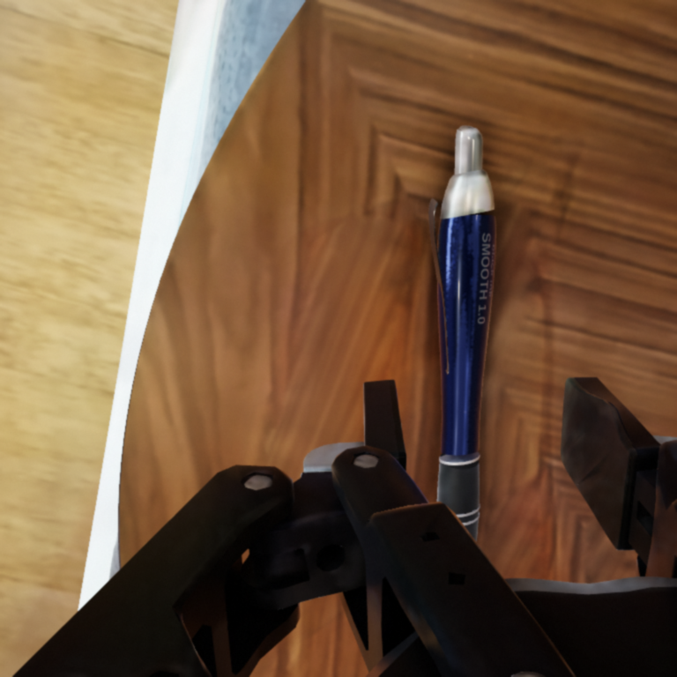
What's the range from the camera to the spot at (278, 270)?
From the viewpoint of this photo, the spot at (278, 270) is 0.195 m away.

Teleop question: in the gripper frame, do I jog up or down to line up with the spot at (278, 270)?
In the tool frame, pointing straight at the spot at (278, 270) requires the gripper to move up.

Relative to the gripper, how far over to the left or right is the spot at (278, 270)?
The side offset from the fingertips to the spot at (278, 270) works out to 0.049 m left.

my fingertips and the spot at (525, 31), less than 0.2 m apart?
Yes.

